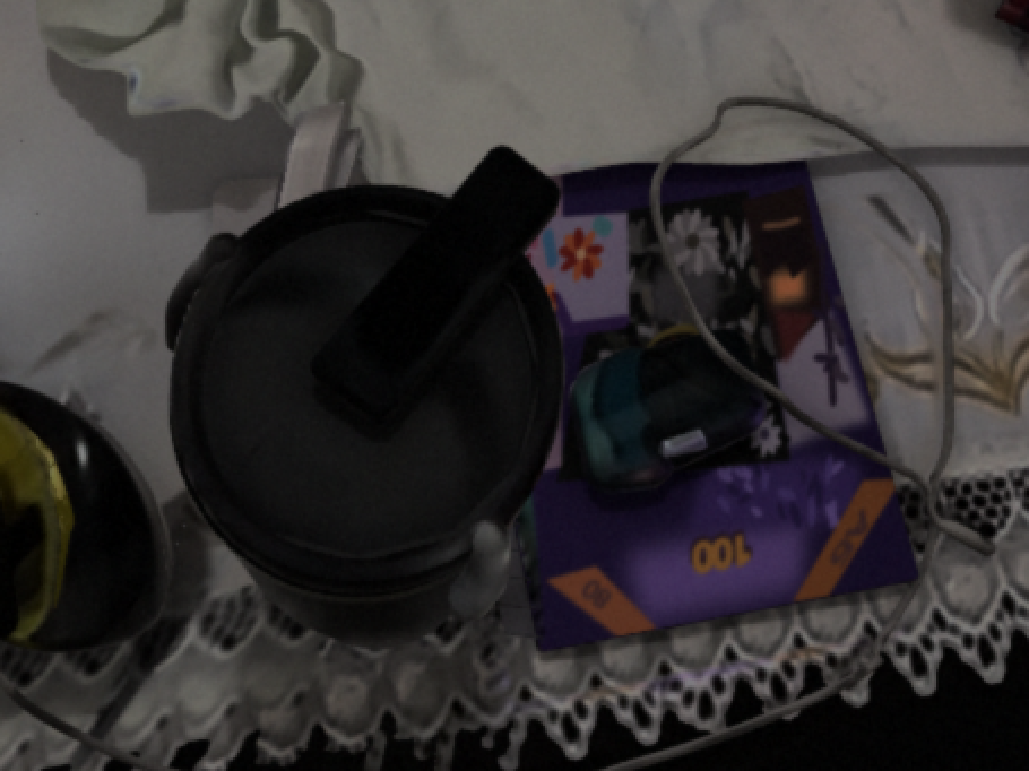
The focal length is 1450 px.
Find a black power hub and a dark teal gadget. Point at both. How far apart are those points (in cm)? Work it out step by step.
Black power hub: at (71, 552), depth: about 49.8 cm
Dark teal gadget: at (672, 412), depth: about 53.2 cm
Difference in the image plane: about 22.0 cm
Depth difference = 53.2 - 49.8 = 3.4 cm
Total distance = sqrt(difference in the image plane^2 + depth difference^2) = sqrt(22.0^2 + 3.4^2) = 22.3 cm
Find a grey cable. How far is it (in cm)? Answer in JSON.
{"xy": [774, 715], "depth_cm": 52.9}
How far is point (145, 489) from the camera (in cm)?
54.4
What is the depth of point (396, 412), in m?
0.336
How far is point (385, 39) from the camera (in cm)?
61.0
